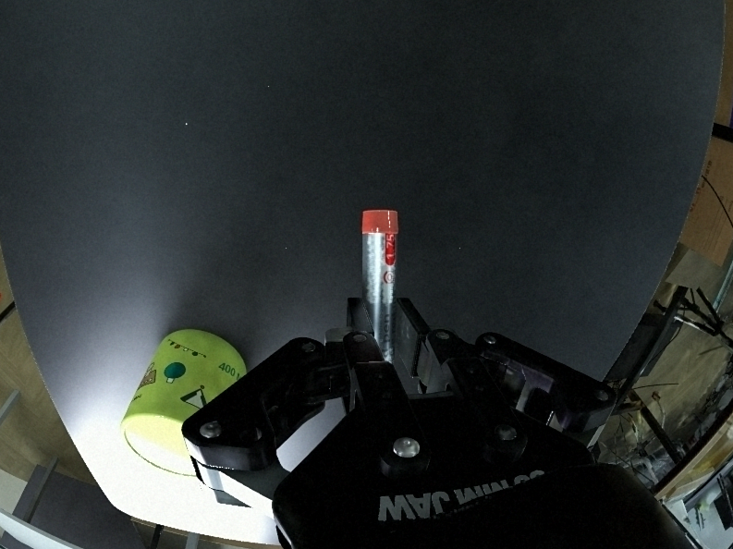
The distance from the camera to point (234,310) comes out to 263 millimeters.
Straight-line distance, point (131,203) to point (541,105): 305 millimeters.
Comparing point (131,203) and point (150,478), the smaller distance from the camera belongs to point (131,203).
The distance from point (150,478) to point (474,214) is 535 millimeters.
